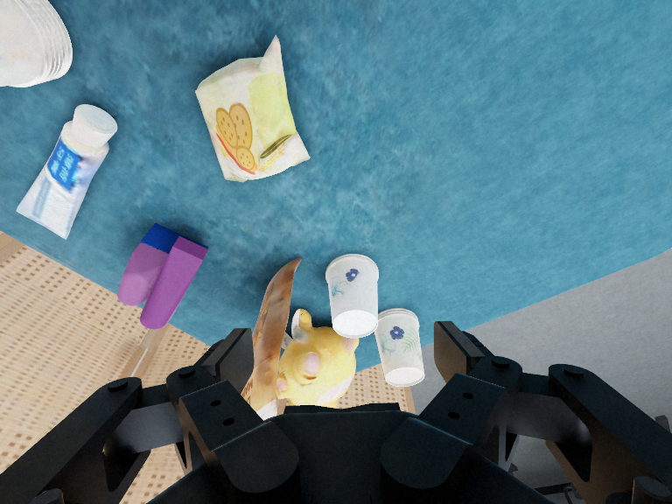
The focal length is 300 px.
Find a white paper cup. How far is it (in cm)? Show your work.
Position in the image: (348, 283)
Endpoints: (352, 253), (352, 337)
Apparent size = 337 − 253 = 84 px
Actual size ≈ 10.8 cm
Distance = focal length × actual size ÷ apparent size = 300 × 10.8 ÷ 84 = 38.6 cm
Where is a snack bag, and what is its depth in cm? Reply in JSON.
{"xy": [244, 98], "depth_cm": 25.8}
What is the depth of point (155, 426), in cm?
9.2
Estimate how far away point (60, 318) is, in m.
0.885
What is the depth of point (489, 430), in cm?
6.7
